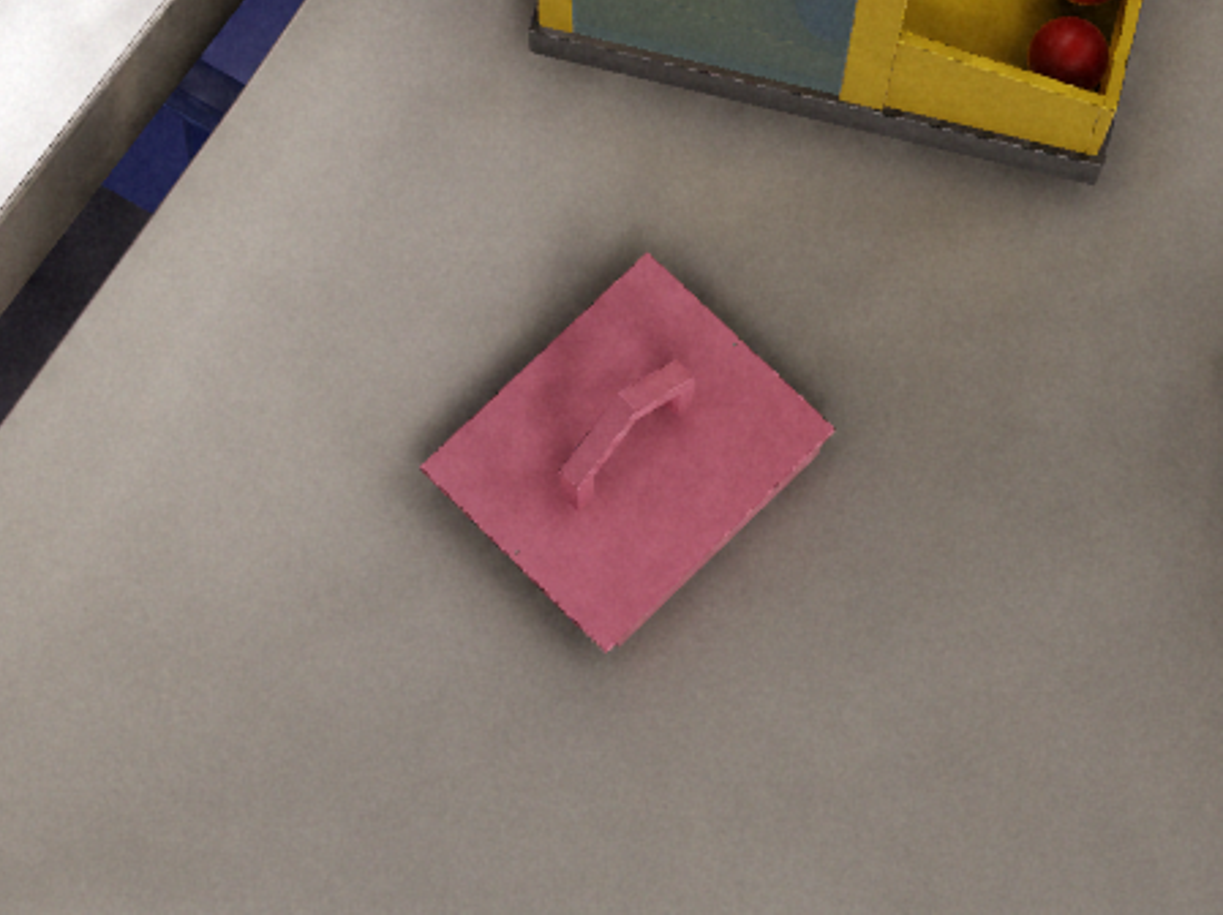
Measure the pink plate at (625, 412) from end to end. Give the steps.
Physical size ≈ 7.3 cm
Opposite edges: (512, 563), (743, 340)
Size in pixels = √((743 − 512)² + (563 − 340)²) = 321 px
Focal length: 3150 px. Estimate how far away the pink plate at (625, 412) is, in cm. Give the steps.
Distance = focal length × physical size ÷ size in pixels = 3150 × 7.3 ÷ 321 = 71.6 cm
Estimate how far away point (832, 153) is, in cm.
72.9
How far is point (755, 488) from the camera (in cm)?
69.7
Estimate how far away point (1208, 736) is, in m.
0.68
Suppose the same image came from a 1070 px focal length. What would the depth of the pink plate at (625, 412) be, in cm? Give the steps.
Distance = focal length × physical size ÷ size in pixels = 1070 × 7.3 ÷ 321 = 24.3 cm
